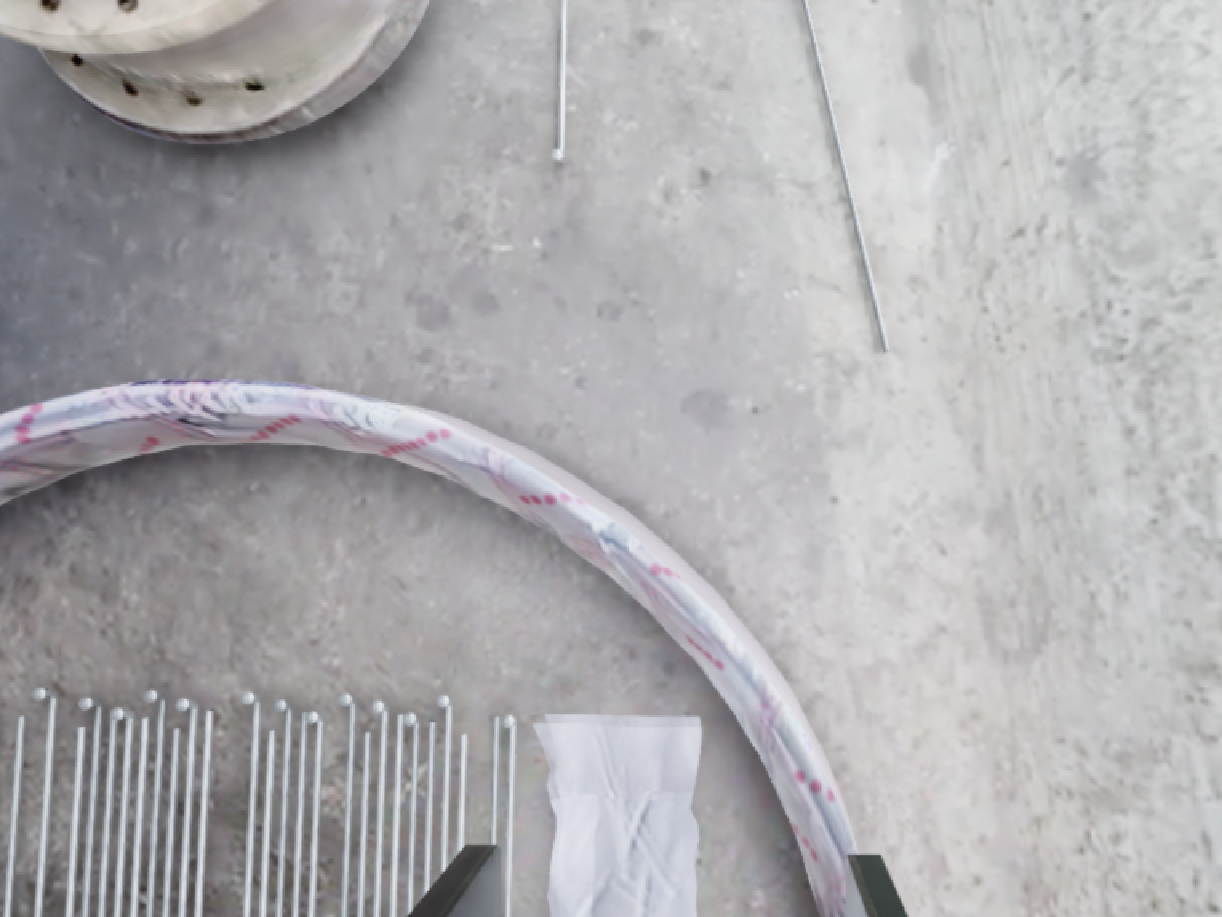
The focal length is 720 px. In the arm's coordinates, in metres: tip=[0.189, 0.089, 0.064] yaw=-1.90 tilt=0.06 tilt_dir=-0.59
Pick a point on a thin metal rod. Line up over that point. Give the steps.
Thin metal rod: pixel (42, 869)
Where the gripper would land: (695, 738)
Offset right in the image ~ -0.249 m
Offset up in the image ~ -0.057 m
Image right, in the arm's axes = (cos(yaw), sin(yaw)) = (cos(-1.90), sin(-1.90)) = (-0.323, -0.946)
Image up, in the arm's axes = (-sin(yaw), cos(yaw)) = (0.946, -0.323)
Move = offset right * image right + offset up * image up = -0.249 * (-0.323, -0.946) + (-0.057) * (0.946, -0.323) = (0.027, 0.254) m
New position = tip + move = (0.189, 0.089) + (0.027, 0.254) = (0.216, 0.343) m
Distance to move = sqrt(0.027**2 + 0.254**2) = 0.255 m
Lined up before moving (within 0.02 m)? 0.255 >= 0.02, so no
